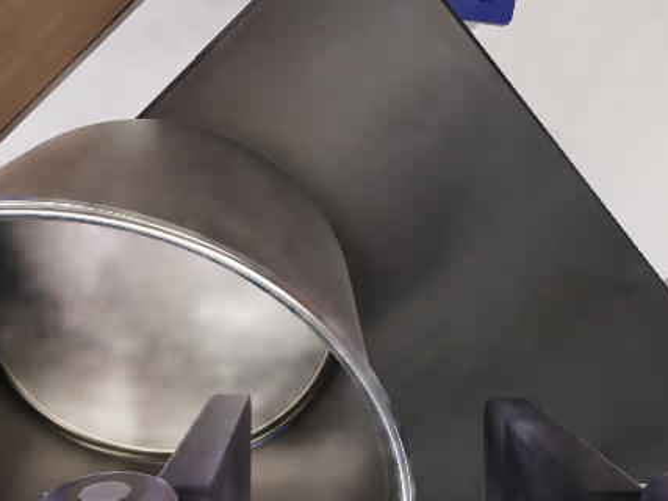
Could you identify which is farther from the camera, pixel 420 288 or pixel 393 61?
pixel 420 288

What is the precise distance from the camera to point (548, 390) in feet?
0.55

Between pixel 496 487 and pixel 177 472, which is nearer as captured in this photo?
pixel 177 472

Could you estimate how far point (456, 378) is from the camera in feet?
0.54

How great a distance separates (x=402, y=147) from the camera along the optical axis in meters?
0.14

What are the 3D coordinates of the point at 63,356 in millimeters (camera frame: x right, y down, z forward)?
(-65, 25, 155)

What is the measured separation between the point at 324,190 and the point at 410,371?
0.170 ft

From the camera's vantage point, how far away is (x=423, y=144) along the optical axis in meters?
0.14

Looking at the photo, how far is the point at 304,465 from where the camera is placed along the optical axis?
146 millimetres

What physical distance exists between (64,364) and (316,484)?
0.07 meters

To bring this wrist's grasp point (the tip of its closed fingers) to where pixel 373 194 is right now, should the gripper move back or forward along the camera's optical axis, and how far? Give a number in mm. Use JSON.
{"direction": "forward", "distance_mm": 46}

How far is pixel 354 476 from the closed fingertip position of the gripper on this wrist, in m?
0.02

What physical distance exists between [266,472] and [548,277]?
81mm

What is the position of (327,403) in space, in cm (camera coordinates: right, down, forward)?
(-0.1, 3.6, 15.4)

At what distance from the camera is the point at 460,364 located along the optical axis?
0.16 meters

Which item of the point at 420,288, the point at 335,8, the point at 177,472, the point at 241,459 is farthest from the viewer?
the point at 420,288

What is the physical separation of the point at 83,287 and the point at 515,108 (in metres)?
0.10

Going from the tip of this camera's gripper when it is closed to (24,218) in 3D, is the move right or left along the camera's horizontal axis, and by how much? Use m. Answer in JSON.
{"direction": "left", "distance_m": 0.041}

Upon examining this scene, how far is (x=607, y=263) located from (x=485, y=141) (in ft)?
0.14

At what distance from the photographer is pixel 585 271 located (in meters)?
0.16

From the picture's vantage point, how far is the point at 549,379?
0.17 metres

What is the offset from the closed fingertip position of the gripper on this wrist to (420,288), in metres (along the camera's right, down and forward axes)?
(0.015, -0.024, 0.056)

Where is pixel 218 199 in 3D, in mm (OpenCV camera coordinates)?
(-17, -8, 98)

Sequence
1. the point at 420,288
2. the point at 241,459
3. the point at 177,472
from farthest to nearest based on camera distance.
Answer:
the point at 420,288 → the point at 241,459 → the point at 177,472

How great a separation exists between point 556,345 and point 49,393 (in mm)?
125

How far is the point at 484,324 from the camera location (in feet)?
0.52

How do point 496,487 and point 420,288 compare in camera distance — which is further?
point 420,288
